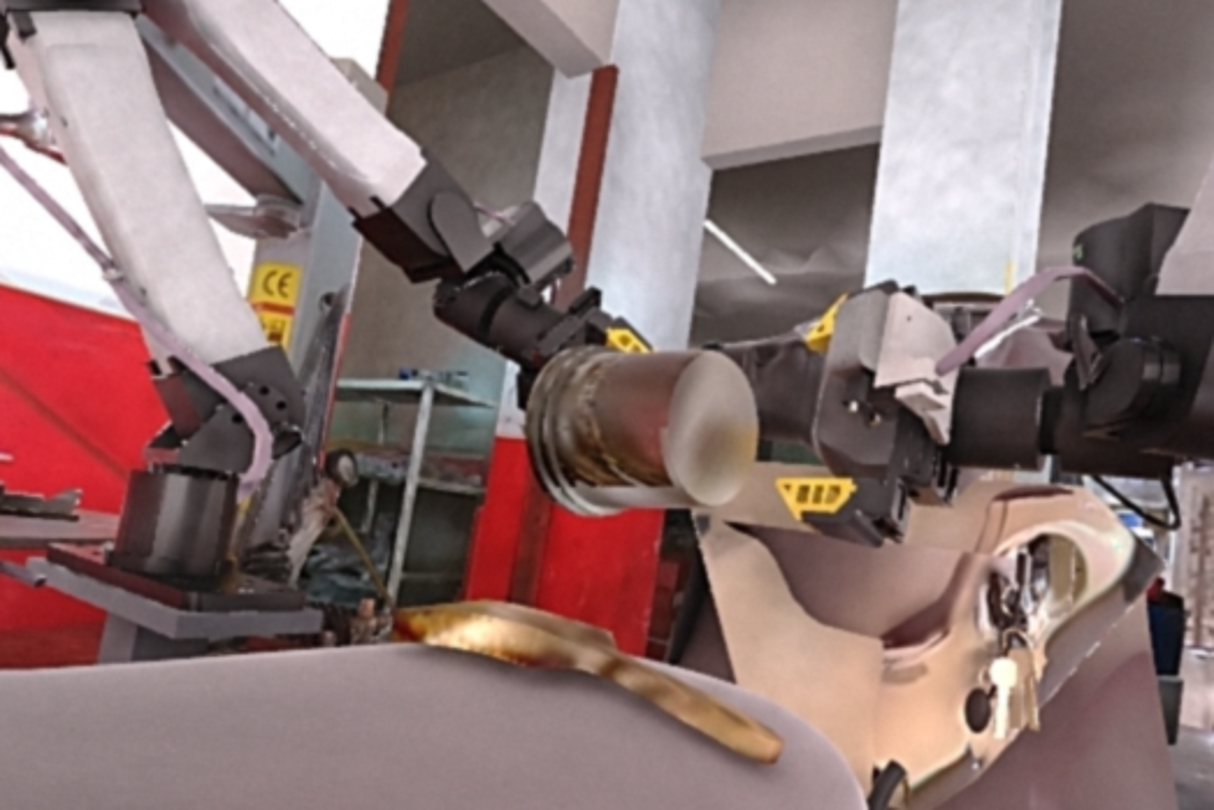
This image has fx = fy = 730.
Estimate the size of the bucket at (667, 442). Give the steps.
Real size ≈ 15.7 cm
Edges: (525, 426), (756, 439)
Size in pixels = √((756 − 525)² + (439 − 426)²) = 231 px
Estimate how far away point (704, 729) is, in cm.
25.1
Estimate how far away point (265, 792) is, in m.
0.16
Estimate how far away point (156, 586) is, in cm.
39.5
